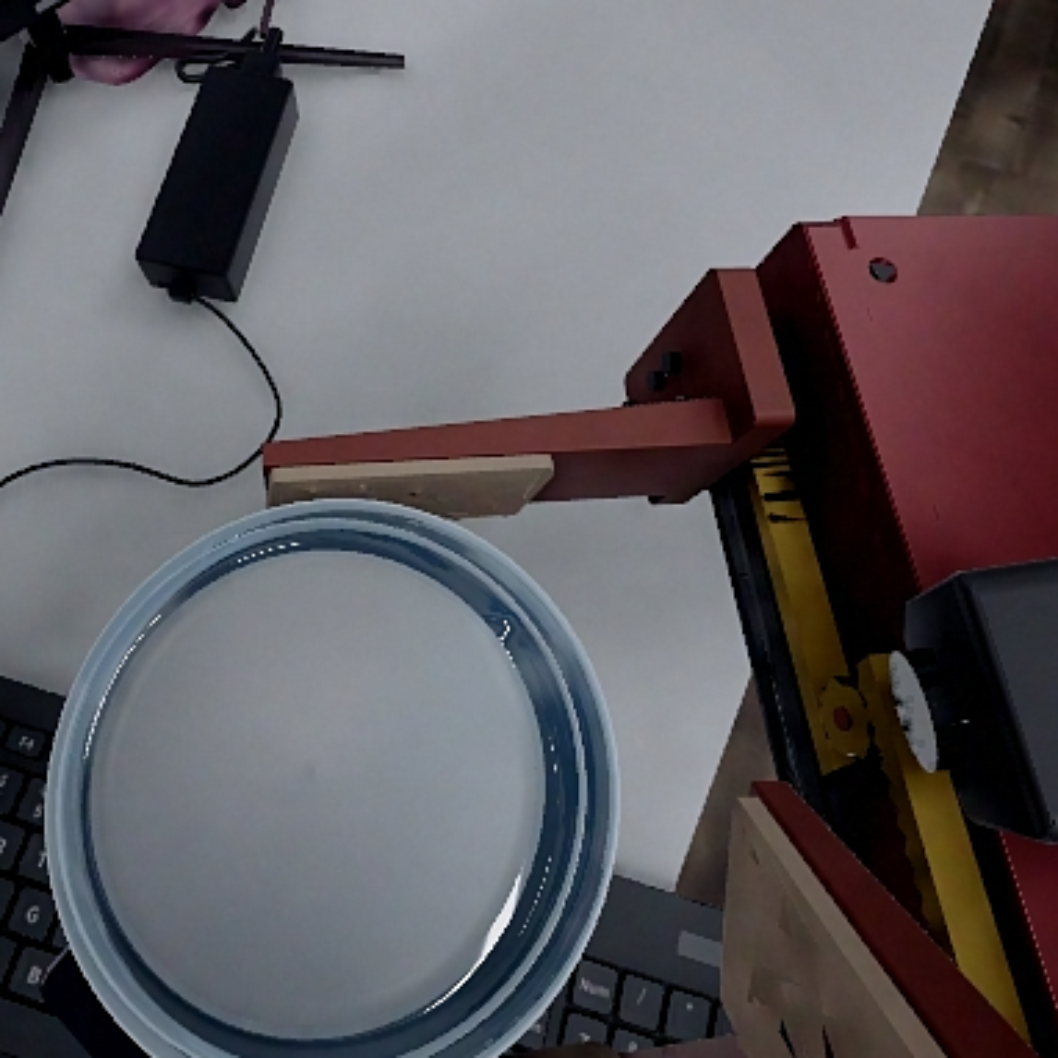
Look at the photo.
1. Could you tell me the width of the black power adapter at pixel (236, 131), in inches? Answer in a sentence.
A gripper closing on the black power adapter at pixel (236, 131) needs an opening of about 2.3 in.
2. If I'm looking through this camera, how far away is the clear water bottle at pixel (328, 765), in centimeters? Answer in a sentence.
The clear water bottle at pixel (328, 765) has a depth from the camera of 7.6 cm.
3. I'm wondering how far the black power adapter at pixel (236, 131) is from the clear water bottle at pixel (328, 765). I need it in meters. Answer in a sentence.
The segment joining the clear water bottle at pixel (328, 765) and the black power adapter at pixel (236, 131) has a length of 0.450 m.
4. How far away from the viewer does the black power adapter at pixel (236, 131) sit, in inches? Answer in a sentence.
The estimated depth of the black power adapter at pixel (236, 131) from the camera is 18.2 in.
